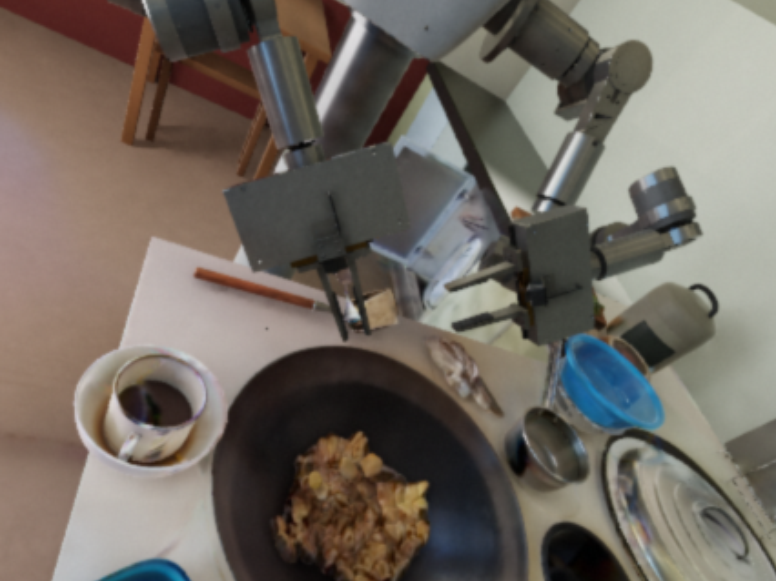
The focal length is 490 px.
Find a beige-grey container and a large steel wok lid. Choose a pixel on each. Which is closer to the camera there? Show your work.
Beige-grey container: pixel (685, 323), depth ~ 141.9 cm
Large steel wok lid: pixel (729, 576), depth ~ 102.1 cm
Depths: 102.1 < 141.9
Closer: large steel wok lid
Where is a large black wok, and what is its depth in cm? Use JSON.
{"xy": [275, 423], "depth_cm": 85.9}
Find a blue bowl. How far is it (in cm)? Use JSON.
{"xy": [596, 376], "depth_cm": 128.0}
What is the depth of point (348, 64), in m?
0.921
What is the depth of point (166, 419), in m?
0.635
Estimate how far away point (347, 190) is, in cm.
46.7
